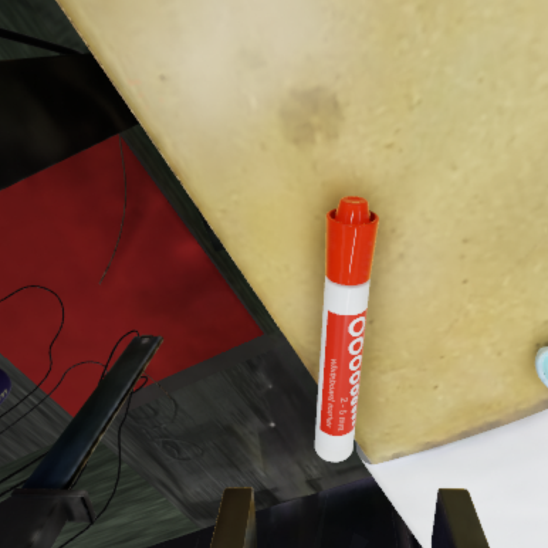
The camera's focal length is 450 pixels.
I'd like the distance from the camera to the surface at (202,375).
Roughly 45.6 inches from the viewpoint.
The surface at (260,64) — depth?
Roughly 5.7 inches.
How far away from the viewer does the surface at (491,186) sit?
Maybe 6.1 inches.
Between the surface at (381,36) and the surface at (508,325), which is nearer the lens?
That would be the surface at (381,36).
